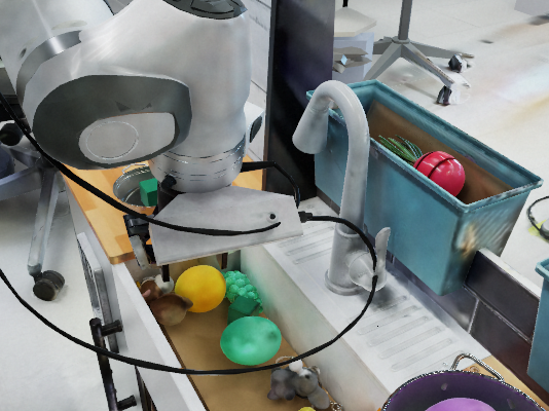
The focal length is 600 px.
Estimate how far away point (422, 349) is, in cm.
59.4
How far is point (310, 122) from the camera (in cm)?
62.6
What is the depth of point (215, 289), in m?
0.72
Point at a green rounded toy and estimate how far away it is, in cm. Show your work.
Position in the image: (241, 336)
Edge pixels: (220, 341), (280, 341)
Apparent size = 280 − 220 = 60 px
Physical size ≈ 6.6 cm
Depth = focal length × physical size ÷ apparent size = 600 × 6.6 ÷ 60 = 66.0 cm
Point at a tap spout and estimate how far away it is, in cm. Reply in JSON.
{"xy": [315, 125], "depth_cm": 62.7}
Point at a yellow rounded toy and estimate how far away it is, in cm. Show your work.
Position in the image: (211, 285)
Edge pixels: (188, 269), (215, 307)
Apparent size = √((215 − 188)² + (307 − 269)²) = 47 px
Physical size ≈ 5.7 cm
Depth = focal length × physical size ÷ apparent size = 600 × 5.7 ÷ 47 = 72.8 cm
